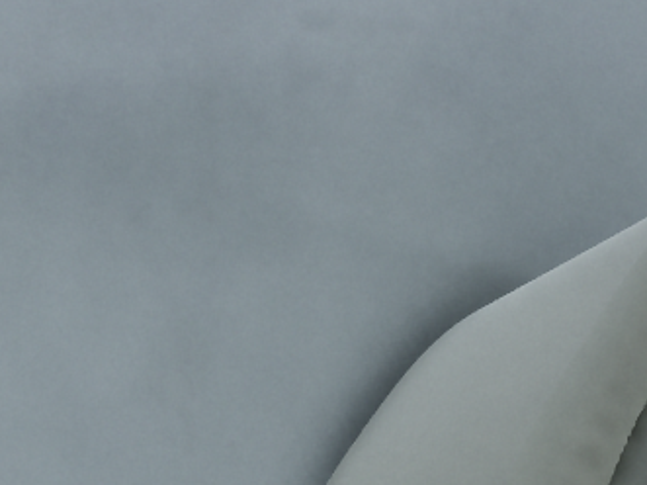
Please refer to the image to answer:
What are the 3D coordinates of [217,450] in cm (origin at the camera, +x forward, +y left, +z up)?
(28.6, 2.2, -4.4)

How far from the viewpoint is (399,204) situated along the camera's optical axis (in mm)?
310

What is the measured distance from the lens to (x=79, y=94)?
295 millimetres

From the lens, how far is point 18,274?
0.928 feet

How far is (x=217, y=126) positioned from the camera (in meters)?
0.302

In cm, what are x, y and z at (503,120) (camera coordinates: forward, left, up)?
(32.3, -4.3, 2.9)

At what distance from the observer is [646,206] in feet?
1.077

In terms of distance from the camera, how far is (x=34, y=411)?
0.277 meters

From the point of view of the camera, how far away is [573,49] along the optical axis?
333mm

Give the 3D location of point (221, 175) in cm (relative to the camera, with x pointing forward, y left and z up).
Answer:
(30.0, 2.2, 1.5)

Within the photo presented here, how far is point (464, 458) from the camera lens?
20.4cm

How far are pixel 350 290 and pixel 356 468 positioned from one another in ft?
0.157

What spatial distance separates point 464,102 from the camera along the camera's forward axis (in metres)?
0.321
